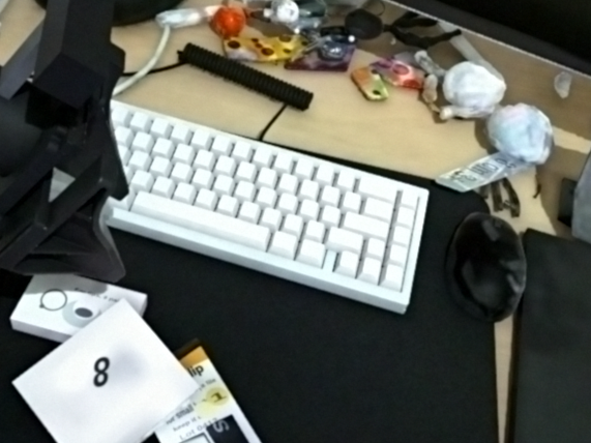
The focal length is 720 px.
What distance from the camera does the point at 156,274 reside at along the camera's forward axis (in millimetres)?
582

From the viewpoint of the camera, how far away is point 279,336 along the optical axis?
56.7cm

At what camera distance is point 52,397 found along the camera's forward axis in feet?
1.595

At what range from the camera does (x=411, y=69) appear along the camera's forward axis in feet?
2.629

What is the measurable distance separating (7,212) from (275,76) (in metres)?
0.409

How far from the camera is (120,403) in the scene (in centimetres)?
49.0

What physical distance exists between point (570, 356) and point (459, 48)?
394mm

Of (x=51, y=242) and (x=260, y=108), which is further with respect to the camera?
(x=260, y=108)

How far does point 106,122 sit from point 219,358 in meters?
0.200

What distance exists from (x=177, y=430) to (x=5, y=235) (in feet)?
0.601

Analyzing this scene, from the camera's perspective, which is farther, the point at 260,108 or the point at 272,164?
the point at 260,108

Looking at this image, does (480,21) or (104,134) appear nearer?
(104,134)

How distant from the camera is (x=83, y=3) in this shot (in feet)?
1.140

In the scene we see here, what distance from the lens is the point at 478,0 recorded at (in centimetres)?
66.0

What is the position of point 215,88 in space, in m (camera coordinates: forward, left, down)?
(0.739, 0.084, -0.139)

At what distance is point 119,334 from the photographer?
1.679ft

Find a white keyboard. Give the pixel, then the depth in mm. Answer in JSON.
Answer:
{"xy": [366, 239], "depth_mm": 610}

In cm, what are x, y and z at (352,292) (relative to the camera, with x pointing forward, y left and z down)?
(58.8, -4.6, 5.7)
